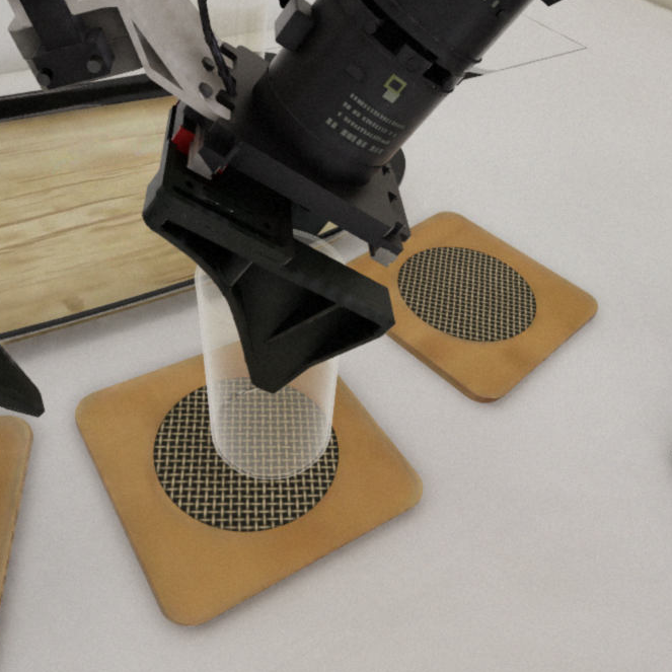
Input: Range to point (123, 198), in mm? Leave out the unit.
Output: 544
Input: Range to point (211, 168), in mm? Leave out the unit.
Output: 229
Input: Range to point (245, 176), in mm? Leave out the unit.
Output: 256
Input: Range to point (487, 351), in mm? Leave out the unit.
Output: 475
Input: Range to point (12, 136), in mm? Leave out the unit.
Output: 585
Input: Range to point (305, 108), in mm? Leave out the unit.
Output: 238
Input: Camera distance of point (358, 77), in mm? Leave out the unit.
Output: 227
